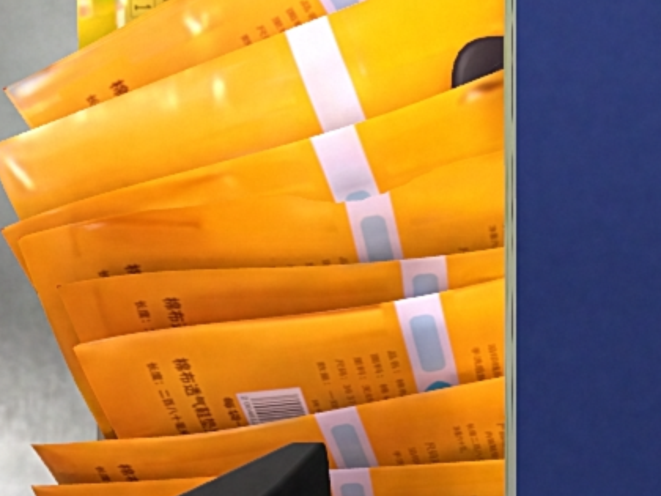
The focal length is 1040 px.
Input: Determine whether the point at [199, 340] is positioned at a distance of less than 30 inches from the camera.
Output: yes
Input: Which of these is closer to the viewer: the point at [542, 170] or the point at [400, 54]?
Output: the point at [542, 170]
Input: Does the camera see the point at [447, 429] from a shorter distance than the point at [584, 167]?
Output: no
